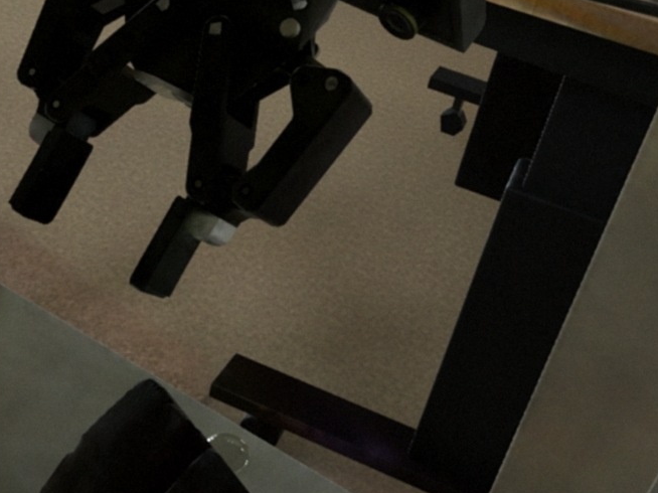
estimated depth of the surface at (x=280, y=206): 0.35 metres.
est. distance the surface at (x=312, y=261) to the surface at (x=280, y=206): 1.32 metres.
distance camera to the surface at (x=594, y=270): 0.29 metres.
z offset the surface at (x=412, y=131) from the surface at (x=455, y=403): 0.98 metres.
the surface at (x=108, y=338) → the surface at (x=594, y=270) length: 1.21 metres.
sensor-to-surface at (x=108, y=338) distance: 1.42 metres.
